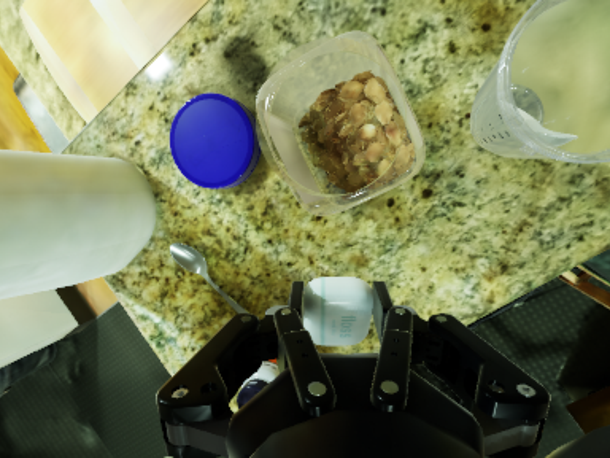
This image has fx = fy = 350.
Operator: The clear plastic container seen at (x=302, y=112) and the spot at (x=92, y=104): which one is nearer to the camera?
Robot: The clear plastic container seen at (x=302, y=112).
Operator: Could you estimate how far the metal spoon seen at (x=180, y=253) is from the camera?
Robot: 472 millimeters.
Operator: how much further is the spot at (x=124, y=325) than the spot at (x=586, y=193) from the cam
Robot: 1413 millimeters.
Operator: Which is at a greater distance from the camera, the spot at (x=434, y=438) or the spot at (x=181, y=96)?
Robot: The spot at (x=181, y=96).
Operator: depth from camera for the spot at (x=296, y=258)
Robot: 442 millimeters.
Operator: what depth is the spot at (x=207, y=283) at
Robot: 480 millimeters.
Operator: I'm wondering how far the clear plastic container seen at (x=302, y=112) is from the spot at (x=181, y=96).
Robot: 164 millimeters.
